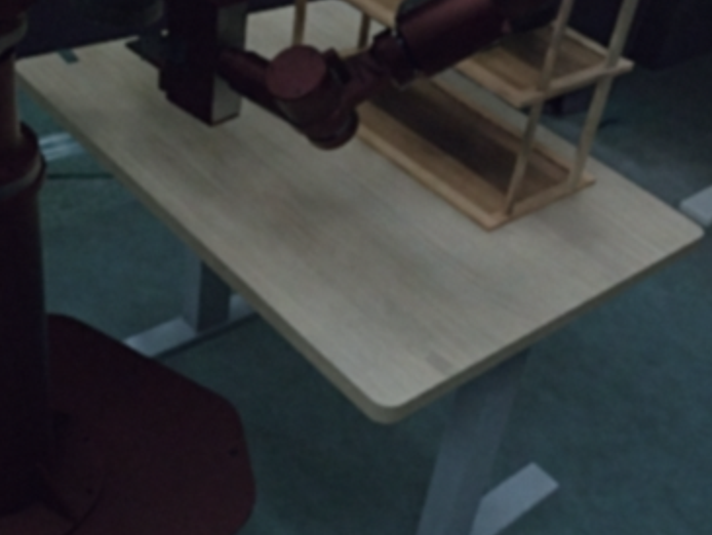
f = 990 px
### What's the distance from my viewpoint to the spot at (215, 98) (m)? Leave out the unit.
1.05

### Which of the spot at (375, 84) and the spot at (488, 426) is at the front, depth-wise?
spot at (375, 84)

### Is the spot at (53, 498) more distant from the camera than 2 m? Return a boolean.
False

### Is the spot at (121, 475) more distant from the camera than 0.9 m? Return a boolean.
True

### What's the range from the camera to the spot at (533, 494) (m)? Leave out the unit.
1.65

